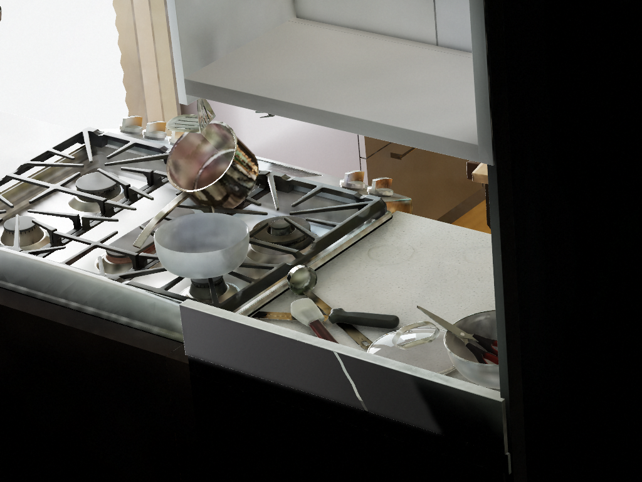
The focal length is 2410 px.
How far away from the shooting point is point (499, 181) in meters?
3.71

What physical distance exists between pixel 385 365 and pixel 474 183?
8.594 ft

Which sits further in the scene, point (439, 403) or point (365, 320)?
point (365, 320)

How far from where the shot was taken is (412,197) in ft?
20.85

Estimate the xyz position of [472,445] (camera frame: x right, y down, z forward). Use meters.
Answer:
(0.249, 0.335, 3.966)

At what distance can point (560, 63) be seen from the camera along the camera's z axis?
140.25 inches

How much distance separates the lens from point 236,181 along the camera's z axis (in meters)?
4.71

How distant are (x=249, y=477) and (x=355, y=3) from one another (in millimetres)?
879

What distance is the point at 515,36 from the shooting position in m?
3.59

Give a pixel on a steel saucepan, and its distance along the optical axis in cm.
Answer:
(218,153), 484.8 cm

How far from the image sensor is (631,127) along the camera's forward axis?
3532 millimetres

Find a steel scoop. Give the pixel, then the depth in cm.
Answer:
[301, 282], 448.6 cm

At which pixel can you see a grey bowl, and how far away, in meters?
(190,248), 4.570 meters

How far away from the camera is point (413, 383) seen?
3988 mm

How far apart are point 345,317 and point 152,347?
0.37 m

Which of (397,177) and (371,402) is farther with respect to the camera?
(397,177)

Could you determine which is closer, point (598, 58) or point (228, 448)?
point (598, 58)

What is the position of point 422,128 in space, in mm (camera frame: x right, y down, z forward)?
(158, -176, 3767)

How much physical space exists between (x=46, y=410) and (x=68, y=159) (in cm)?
65.8

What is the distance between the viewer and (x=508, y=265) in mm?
3788
